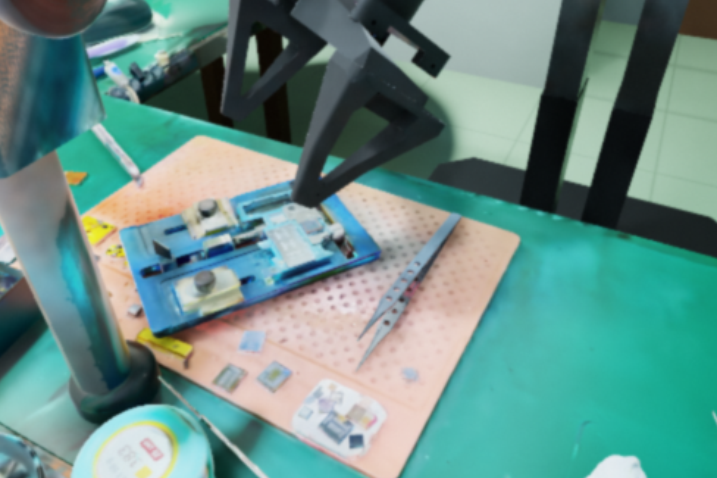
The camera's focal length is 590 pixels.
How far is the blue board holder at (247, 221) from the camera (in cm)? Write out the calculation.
Physical size ~ 13.0 cm
Edge pixels: (135, 285), (348, 209)
Apparent size = sqrt((348 - 135)**2 + (285 - 209)**2) = 226 px
Depth = focal length * physical size / apparent size = 590 * 13.0 / 226 = 33.9 cm
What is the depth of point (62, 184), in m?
0.208
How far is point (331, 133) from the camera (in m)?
0.269
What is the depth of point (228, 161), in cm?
43.0
